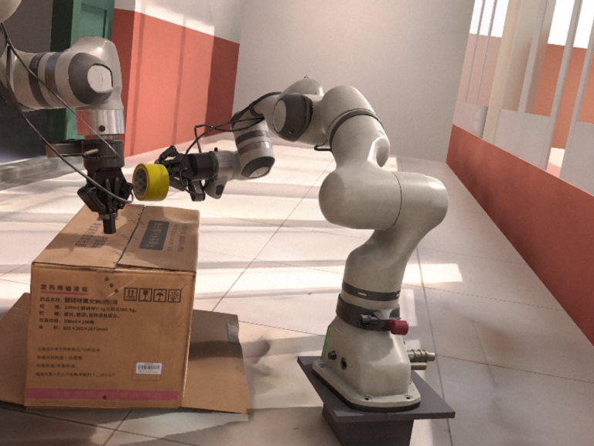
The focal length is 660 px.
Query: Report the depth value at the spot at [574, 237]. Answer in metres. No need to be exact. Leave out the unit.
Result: 2.2
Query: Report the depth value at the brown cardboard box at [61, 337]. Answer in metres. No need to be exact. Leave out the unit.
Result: 1.2
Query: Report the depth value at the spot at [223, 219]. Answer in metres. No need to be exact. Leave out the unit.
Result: 2.9
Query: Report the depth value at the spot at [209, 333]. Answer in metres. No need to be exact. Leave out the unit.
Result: 1.6
